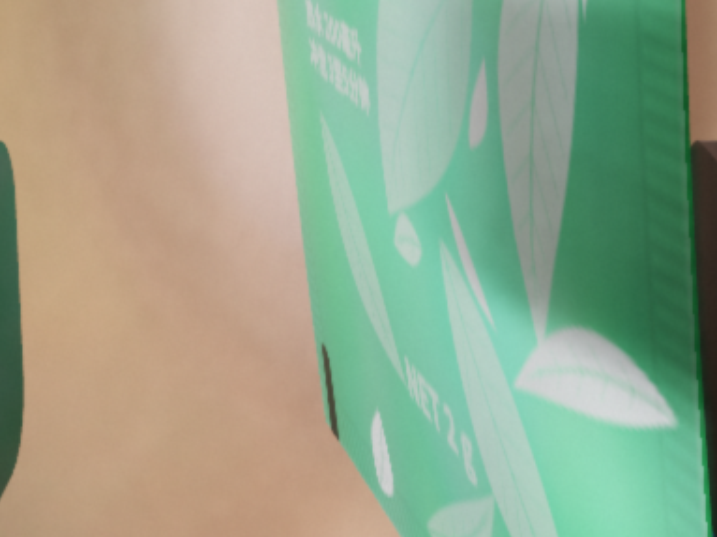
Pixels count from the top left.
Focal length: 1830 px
<question>Need the farther of point column 315, row 315 and the green packet at column 573, row 438 from the camera.</question>
<answer>Point column 315, row 315.</answer>
<question>How far does point column 382, row 60 sit from the green packet at column 573, row 438? A rough figure will do.</question>
<answer>4 cm.</answer>
<question>What distance is point column 624, row 377 from the camera at? A rough figure will do.</question>
<answer>11 cm.</answer>
<question>Kindly provide the distance between point column 302, row 365 and point column 624, row 377. A rough figure will do.</question>
<answer>10 cm.</answer>
<question>How far away from the viewer does point column 221, row 249 sit? A rough figure will do.</question>
<answer>22 cm.</answer>
